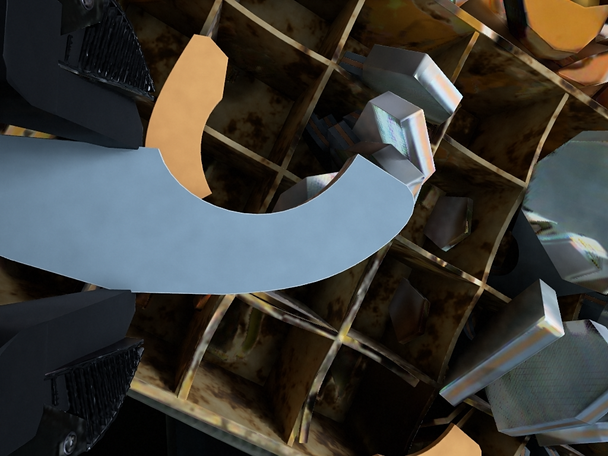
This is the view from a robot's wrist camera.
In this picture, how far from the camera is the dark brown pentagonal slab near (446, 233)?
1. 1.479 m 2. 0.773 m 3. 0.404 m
3
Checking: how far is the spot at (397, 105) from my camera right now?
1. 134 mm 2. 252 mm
2
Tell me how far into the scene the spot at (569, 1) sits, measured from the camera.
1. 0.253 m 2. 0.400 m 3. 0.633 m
2
